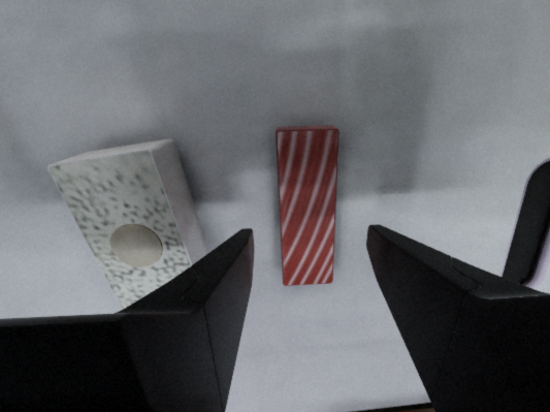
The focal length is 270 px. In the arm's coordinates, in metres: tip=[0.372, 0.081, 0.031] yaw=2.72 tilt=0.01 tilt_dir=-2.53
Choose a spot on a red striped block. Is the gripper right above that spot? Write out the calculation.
Red striped block: at (312, 196)
Where the gripper would land: (307, 222)
Error right in the picture: about 0.002 m
Error up in the picture: about 0.013 m
Picture right, in the arm's axes = (cos(yaw), sin(yaw)) = (cos(2.72), sin(2.72)) = (-0.912, 0.409)
Picture up, in the arm's axes = (-sin(yaw), cos(yaw)) = (-0.409, -0.912)
Move = error right * picture right + error up * picture up = 0.002 * (-0.912, 0.409) + 0.013 * (-0.409, -0.912) = (-0.007, -0.011) m
Target = tip + move = (0.372, 0.081) + (-0.007, -0.011) = (0.365, 0.070) m
Distance to move = sqrt((-0.007)^2 + (-0.011)^2) = 0.013 m
Lined up (within 0.02 m)? 0.013 < 0.02, so yes
